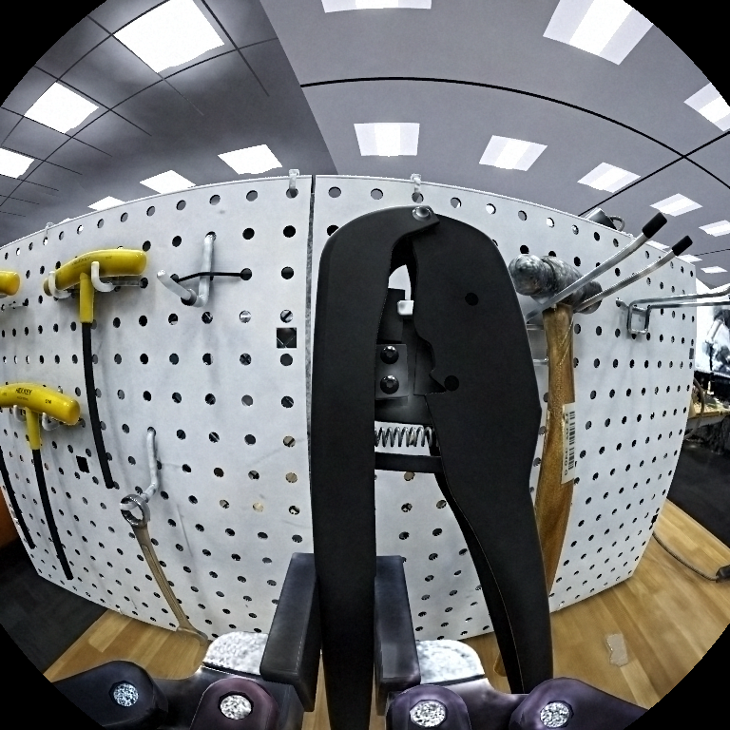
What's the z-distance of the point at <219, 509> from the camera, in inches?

7.3in.

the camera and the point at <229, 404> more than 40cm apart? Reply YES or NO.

NO.

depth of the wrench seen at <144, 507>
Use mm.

142mm.

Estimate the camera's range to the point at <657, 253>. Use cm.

18.6cm.

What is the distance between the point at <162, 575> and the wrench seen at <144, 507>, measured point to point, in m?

0.061m.

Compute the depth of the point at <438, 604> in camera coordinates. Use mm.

211mm.

